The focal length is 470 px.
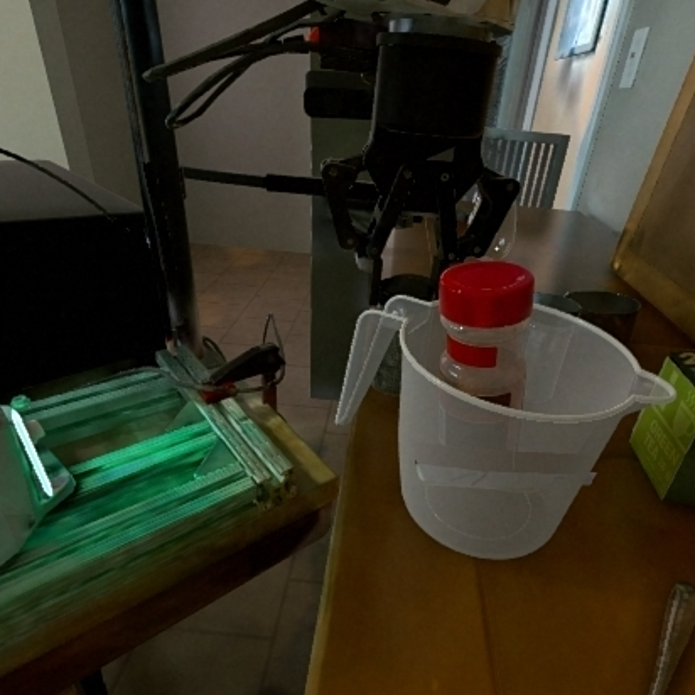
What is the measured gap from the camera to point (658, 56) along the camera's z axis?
3.129 feet

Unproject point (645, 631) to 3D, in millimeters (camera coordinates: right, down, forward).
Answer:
(156, 149, 229)

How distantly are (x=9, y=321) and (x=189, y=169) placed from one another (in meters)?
0.356

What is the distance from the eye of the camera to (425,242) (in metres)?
0.859

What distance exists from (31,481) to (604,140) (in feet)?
4.488

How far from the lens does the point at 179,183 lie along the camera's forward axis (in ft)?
1.761

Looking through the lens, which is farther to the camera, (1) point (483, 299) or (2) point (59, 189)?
(2) point (59, 189)

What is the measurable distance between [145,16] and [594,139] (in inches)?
46.23

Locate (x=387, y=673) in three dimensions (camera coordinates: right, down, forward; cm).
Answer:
(1.9, 15.2, 21.1)

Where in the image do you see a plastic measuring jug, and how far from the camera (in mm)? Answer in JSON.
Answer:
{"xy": [515, 506], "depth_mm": 227}

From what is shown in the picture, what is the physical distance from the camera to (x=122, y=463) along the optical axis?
0.432 metres

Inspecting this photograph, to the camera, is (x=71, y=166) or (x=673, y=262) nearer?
(x=673, y=262)

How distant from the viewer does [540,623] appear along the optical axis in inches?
9.14

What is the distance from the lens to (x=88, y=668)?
15.07 inches

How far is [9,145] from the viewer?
5.252ft

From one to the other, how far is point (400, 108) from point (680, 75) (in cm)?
92.5

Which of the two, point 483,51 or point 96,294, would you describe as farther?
point 96,294

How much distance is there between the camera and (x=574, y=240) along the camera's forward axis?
3.062ft
